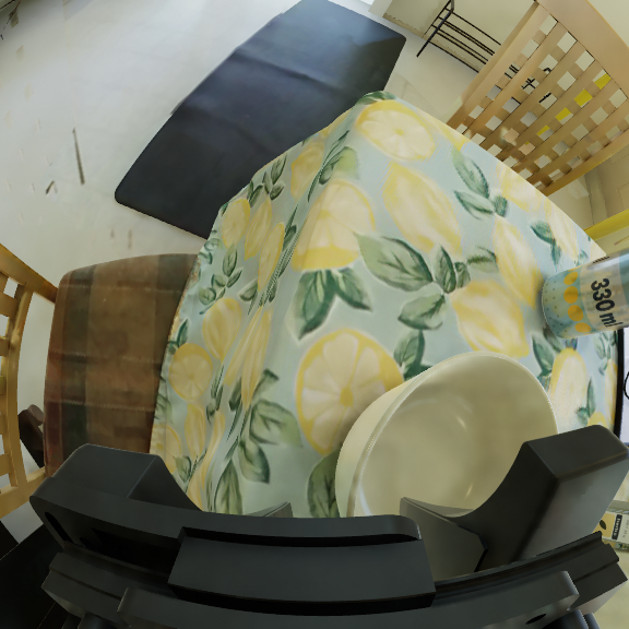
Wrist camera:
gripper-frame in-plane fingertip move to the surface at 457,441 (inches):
right 3.1, down 0.7
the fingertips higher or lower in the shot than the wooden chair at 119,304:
lower
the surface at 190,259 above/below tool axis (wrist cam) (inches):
up 2.9
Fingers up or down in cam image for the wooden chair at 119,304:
up
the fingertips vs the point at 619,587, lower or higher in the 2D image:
higher
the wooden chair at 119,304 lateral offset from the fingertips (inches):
left 12.4
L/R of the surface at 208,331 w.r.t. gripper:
left
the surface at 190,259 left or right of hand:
left
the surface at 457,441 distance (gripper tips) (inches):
4.1
